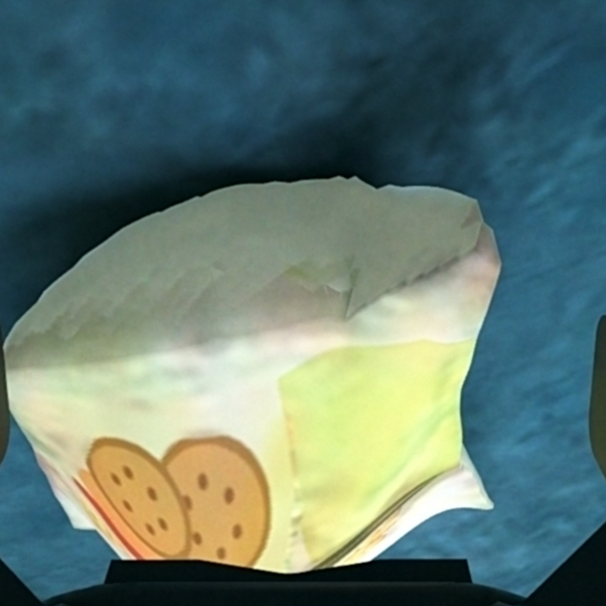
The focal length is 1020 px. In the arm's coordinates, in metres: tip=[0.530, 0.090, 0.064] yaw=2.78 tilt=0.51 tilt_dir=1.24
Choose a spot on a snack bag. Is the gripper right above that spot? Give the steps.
Snack bag: at (254, 410)
Going straight down, the gripper lands at: (300, 343)
Gap right in the image ~ -0.008 m
Gap up in the image ~ -0.014 m
Image right, in the arm's axes = (cos(yaw), sin(yaw)) = (cos(2.78), sin(2.78)) = (-0.935, 0.354)
Image up, in the arm's axes = (-sin(yaw), cos(yaw)) = (-0.354, -0.935)
Move = gap right * image right + gap up * image up = -0.008 * (-0.935, 0.354) + (-0.014) * (-0.354, -0.935) = (0.012, 0.010) m
Target = tip + move = (0.530, 0.090) + (0.012, 0.010) = (0.542, 0.100) m
Distance to move = sqrt(0.012**2 + 0.010**2) = 0.016 m
Lined up (within 0.02 m)? 0.016 < 0.02, so yes
